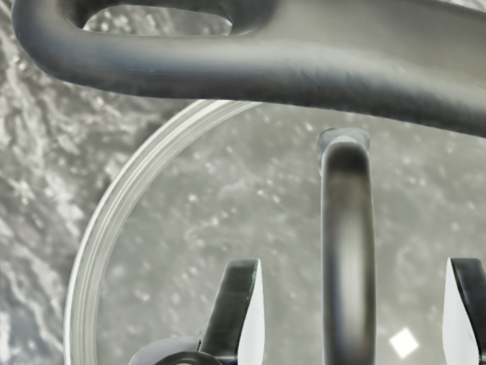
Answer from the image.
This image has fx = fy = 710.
What is the distance between the camera and the surface at x=25, y=206? [metres] Number only. -> 0.238
Is the closest approach of the TCP's axis to the surface at x=332, y=223 within 0.027 m? Answer yes or no. -> Yes
Please say whether the surface at x=16, y=157 lies to the right of the robot's hand. Answer yes or no. -> No
Relative to the hand, does the surface at x=25, y=206 fall on the left or right? -> left
For this image, determine the depth of the surface at x=332, y=223. [metres] Number only. -> 0.157
Estimate how much forward motion is left before the fingertips draw level with the surface at x=16, y=157. [metres] Number only. -> 0.097
